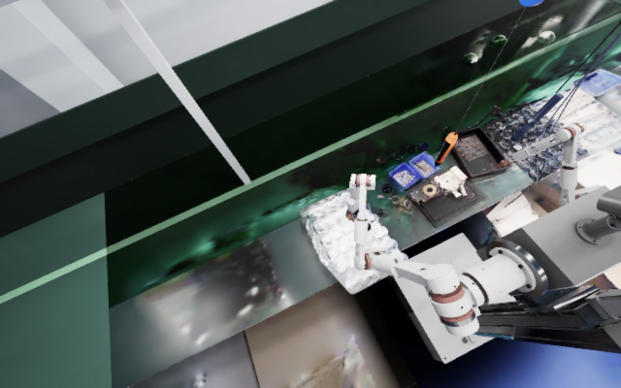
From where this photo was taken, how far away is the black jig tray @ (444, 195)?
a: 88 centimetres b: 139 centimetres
b
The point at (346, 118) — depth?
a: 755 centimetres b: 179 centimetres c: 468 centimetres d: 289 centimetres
b
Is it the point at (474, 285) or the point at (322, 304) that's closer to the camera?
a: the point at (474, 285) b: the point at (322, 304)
a
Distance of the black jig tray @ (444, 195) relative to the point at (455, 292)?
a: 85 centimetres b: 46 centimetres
a
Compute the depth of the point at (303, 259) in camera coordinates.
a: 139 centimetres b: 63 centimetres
a
